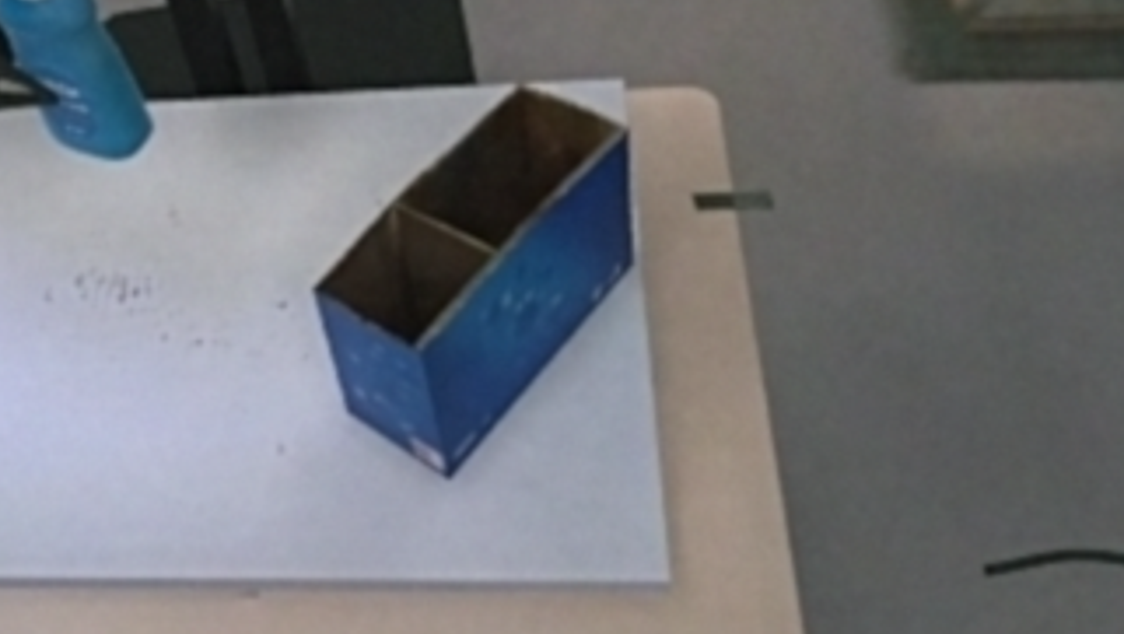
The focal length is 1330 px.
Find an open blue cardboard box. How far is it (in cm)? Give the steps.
Pixel: (488, 302)
Endpoints: (353, 416), (609, 118)
Size in the image = sqrt((609 - 353)**2 + (416 - 118)**2) = 393 px
Actual size ~ 29.7 cm
Depth = focal length * actual size / size in the image = 1330 * 29.7 / 393 = 100.5 cm
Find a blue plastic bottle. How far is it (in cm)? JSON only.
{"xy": [110, 110], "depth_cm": 102.4}
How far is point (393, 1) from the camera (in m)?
2.024
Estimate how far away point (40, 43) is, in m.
0.985
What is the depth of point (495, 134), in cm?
103.5
